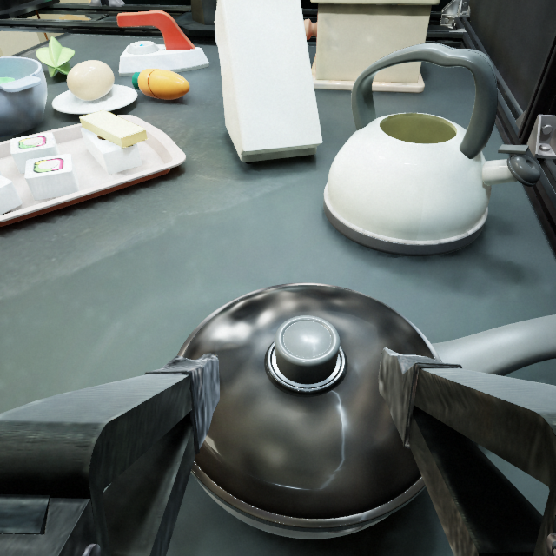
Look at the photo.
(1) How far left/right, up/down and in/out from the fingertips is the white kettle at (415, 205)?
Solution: right: 8.4 cm, then up: 2.0 cm, then forward: 16.2 cm
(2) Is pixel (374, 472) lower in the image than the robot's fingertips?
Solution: yes
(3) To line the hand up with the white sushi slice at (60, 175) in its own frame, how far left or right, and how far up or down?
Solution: left: 18.9 cm, then up: 2.9 cm
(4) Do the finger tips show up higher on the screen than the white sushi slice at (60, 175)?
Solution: no
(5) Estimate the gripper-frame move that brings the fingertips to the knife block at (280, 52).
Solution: left: 0.5 cm, then up: 12.9 cm, then forward: 30.5 cm
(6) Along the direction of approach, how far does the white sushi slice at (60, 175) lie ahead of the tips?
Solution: about 24.8 cm
